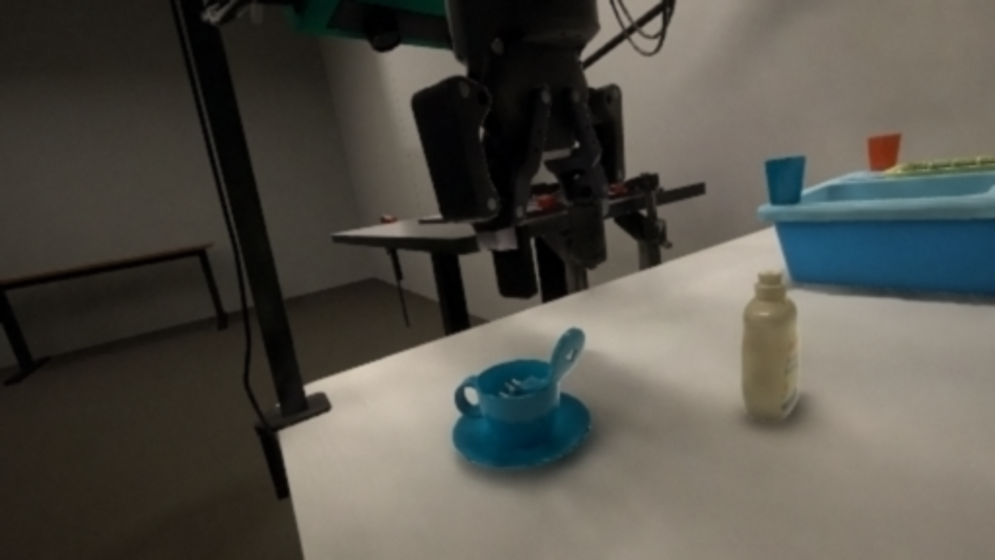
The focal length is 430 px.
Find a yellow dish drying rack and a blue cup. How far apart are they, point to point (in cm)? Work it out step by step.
Yellow dish drying rack: at (966, 160), depth ≈ 62.6 cm
Blue cup: at (517, 432), depth ≈ 27.5 cm
Gap in the image plane ≈ 72.3 cm
Depth gap = 62.6 − 27.5 = 35.1 cm
Straight-line distance = √(gap in the image plane² + depth gap²) = √(72.3² + 35.1²) = 80.4 cm
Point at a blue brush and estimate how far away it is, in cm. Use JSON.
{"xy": [564, 343], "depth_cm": 24.2}
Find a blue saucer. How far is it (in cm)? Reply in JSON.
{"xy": [465, 432], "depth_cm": 31.4}
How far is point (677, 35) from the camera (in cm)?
123.5
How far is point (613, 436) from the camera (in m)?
0.292
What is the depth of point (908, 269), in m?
0.448
